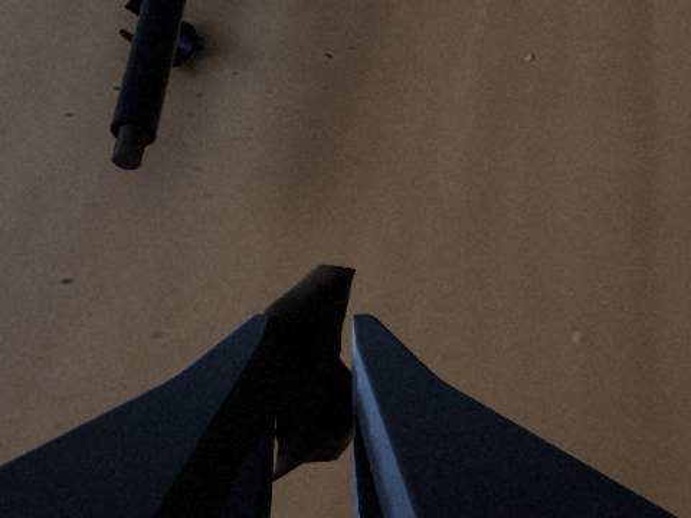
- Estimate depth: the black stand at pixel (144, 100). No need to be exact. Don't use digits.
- twenty-seven centimetres
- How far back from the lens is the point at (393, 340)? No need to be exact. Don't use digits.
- ten centimetres
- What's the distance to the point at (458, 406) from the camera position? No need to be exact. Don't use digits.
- eight centimetres
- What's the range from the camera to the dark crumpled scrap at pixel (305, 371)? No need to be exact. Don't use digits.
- twelve centimetres
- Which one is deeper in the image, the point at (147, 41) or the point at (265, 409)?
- the point at (147, 41)
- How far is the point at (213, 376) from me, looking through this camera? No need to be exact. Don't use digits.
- eight centimetres
